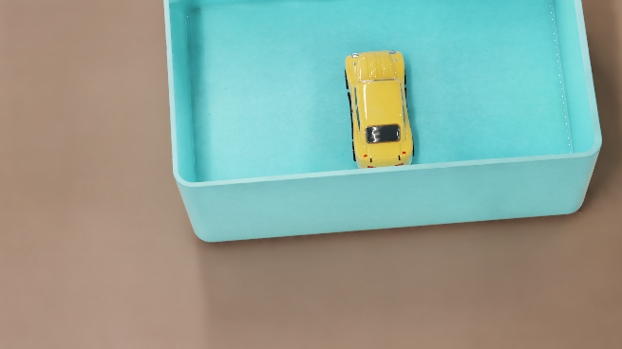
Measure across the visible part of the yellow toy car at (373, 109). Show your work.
True size ≈ 4.5 cm
Edge pixels: (350, 112), (407, 106)
Size in the image = √((407 - 350)² + (112 - 106)²) = 57 px
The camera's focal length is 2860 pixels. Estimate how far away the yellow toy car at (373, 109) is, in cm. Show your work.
Distance from the camera = focal length · true size / size in the image = 2860 · 4.5 / 57 = 225.8 cm
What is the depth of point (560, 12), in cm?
228.5
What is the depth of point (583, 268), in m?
2.210
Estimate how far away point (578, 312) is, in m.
2.190
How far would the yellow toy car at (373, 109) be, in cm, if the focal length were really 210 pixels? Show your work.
Distance from the camera = focal length · true size / size in the image = 210 · 4.5 / 57 = 16.6 cm
